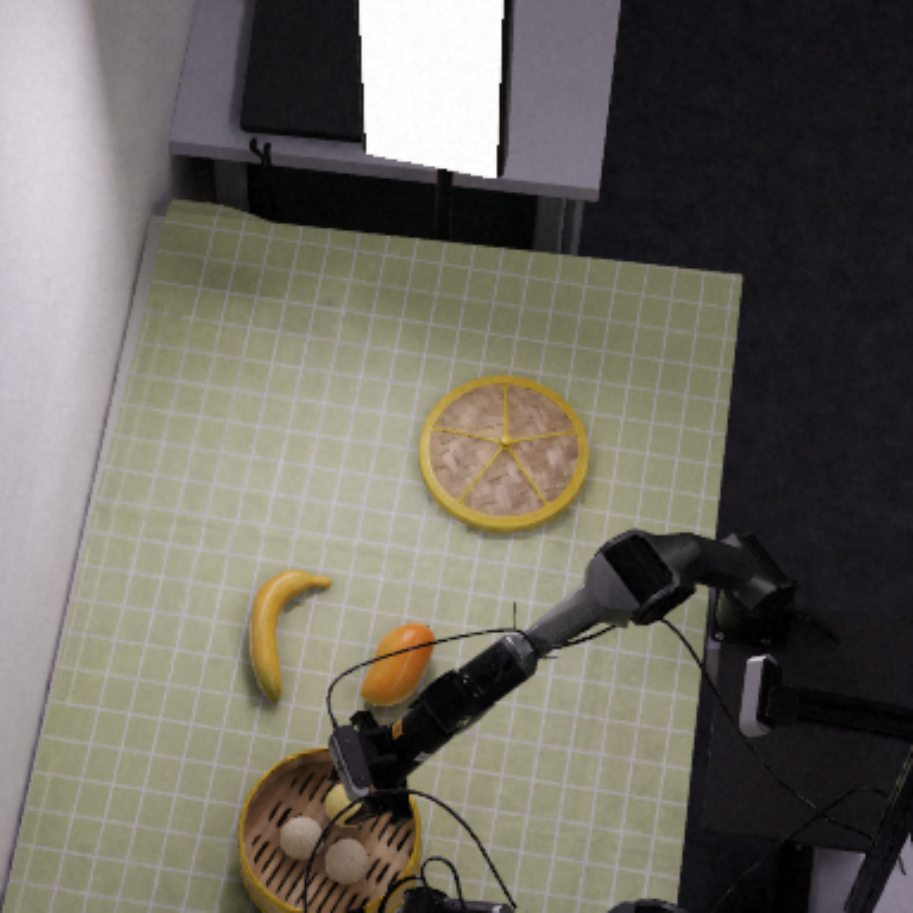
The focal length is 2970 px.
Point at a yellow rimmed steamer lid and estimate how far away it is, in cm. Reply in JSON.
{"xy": [524, 412], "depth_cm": 384.7}
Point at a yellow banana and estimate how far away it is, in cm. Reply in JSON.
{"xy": [284, 590], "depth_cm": 372.1}
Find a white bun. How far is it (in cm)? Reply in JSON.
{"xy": [350, 864], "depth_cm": 352.1}
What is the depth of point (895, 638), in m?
3.74
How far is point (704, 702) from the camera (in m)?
4.51
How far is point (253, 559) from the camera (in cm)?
377.4
